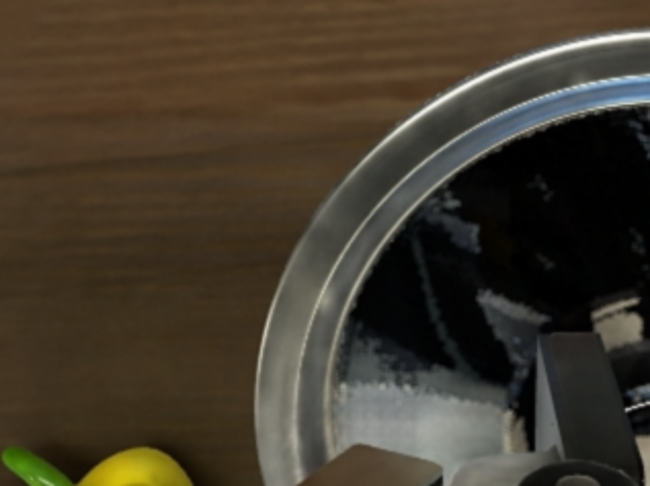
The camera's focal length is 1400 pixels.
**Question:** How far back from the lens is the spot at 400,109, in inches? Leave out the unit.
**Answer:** 12

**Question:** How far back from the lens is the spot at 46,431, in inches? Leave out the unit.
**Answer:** 14

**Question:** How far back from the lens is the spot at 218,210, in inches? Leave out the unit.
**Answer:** 13

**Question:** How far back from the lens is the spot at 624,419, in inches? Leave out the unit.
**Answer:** 6

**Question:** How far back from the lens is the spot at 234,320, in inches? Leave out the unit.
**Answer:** 13

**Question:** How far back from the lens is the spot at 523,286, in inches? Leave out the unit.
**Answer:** 7

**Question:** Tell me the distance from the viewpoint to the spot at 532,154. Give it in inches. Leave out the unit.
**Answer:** 6

